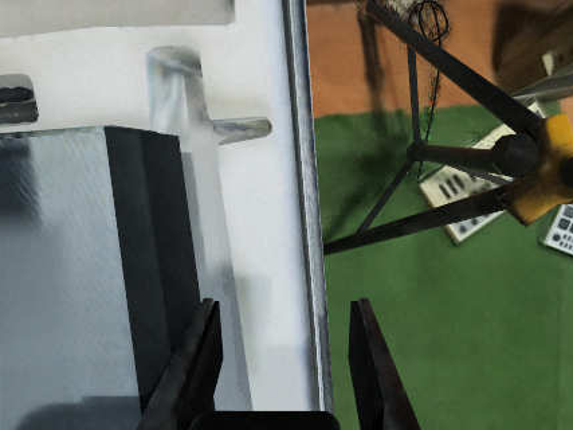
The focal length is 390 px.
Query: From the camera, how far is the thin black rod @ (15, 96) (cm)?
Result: It's roughly 18.7 centimeters from the lens.
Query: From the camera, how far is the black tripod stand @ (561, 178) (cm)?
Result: It's roughly 41.3 centimeters from the lens.
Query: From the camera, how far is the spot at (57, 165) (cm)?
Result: It's roughly 12.4 centimeters from the lens.
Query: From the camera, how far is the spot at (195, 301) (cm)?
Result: It's roughly 16.7 centimeters from the lens.
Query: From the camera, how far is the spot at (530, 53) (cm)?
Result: It's roughly 82.2 centimeters from the lens.
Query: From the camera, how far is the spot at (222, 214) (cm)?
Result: It's roughly 22.9 centimeters from the lens.
